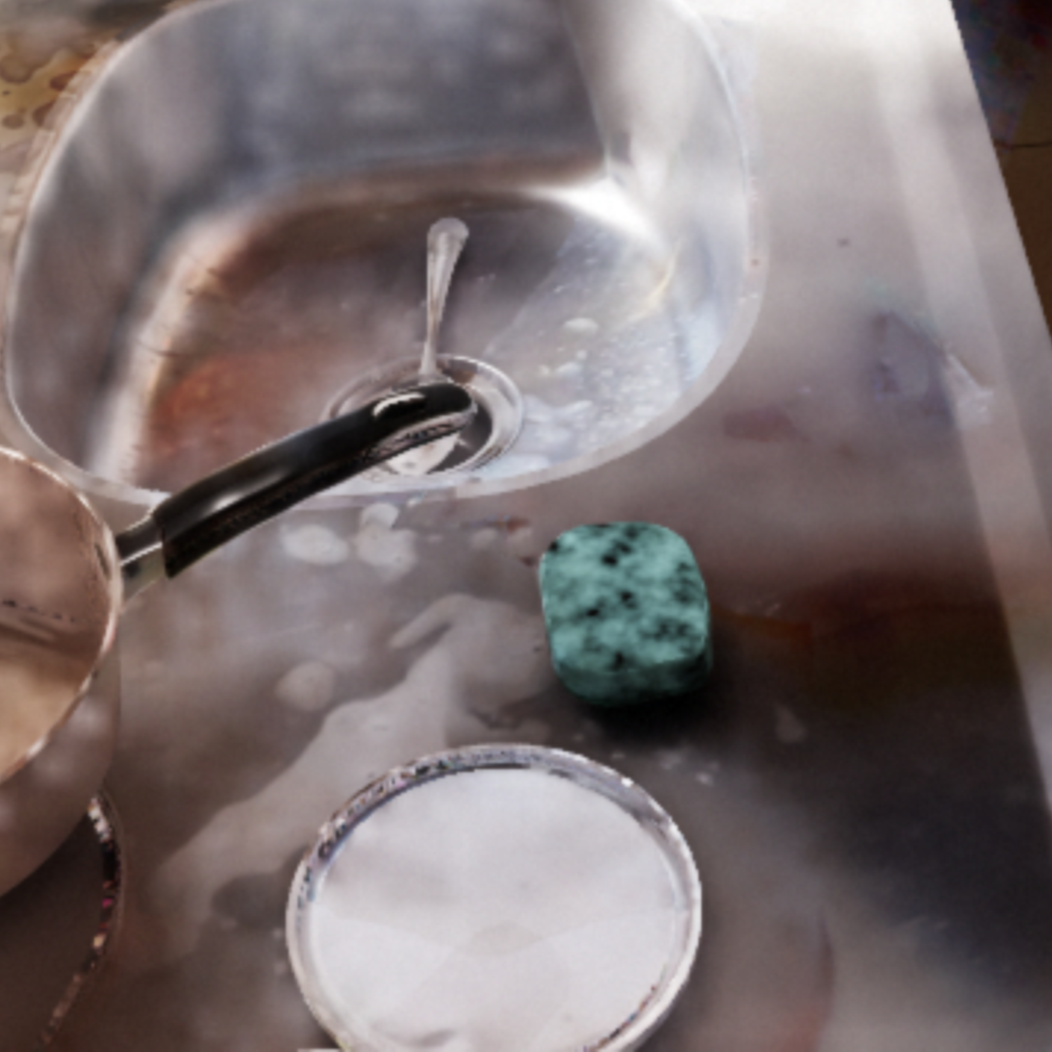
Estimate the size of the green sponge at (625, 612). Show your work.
True size: about 5.5 cm
Endpoints: (545, 623), (709, 601)
Size in the image = sqrt((709 - 545)^2 + (623 - 601)^2) = 165 px
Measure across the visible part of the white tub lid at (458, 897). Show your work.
True size: about 12.6 cm
Endpoints: (289, 897), (701, 897)
Size in the image = 701 - 289 = 412 px
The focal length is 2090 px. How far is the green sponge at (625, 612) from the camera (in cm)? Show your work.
Depth = focal length * true size / size in the image = 2090 * 5.5 / 165 = 69.7 cm
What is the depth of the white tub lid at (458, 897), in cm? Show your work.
Depth = focal length * true size / size in the image = 2090 * 12.6 / 412 = 63.9 cm
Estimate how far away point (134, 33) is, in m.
1.095
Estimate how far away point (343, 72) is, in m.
1.155
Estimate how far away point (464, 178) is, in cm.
118.1
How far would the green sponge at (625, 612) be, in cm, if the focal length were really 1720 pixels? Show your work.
Depth = focal length * true size / size in the image = 1720 * 5.5 / 165 = 57.3 cm
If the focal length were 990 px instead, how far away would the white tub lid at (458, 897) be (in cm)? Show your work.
Depth = focal length * true size / size in the image = 990 * 12.6 / 412 = 30.3 cm
